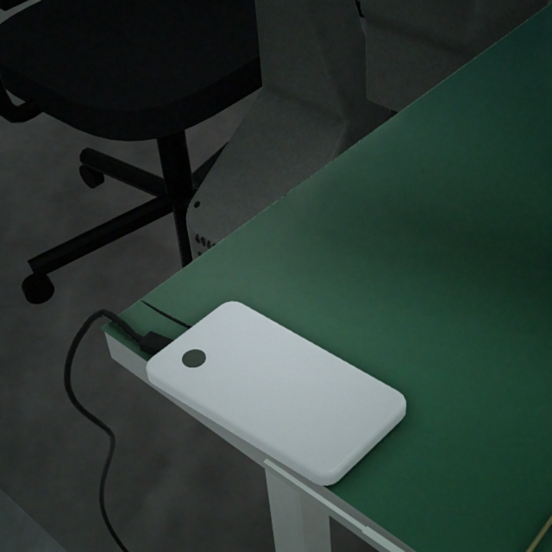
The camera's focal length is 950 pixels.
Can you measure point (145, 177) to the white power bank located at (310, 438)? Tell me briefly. Around 137.0 centimeters, point to point.
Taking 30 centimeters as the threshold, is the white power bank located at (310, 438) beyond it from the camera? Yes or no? Yes
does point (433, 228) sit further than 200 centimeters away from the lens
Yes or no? No
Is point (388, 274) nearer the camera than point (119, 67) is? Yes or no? Yes
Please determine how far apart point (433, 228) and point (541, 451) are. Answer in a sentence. It's about 21.9 centimeters.
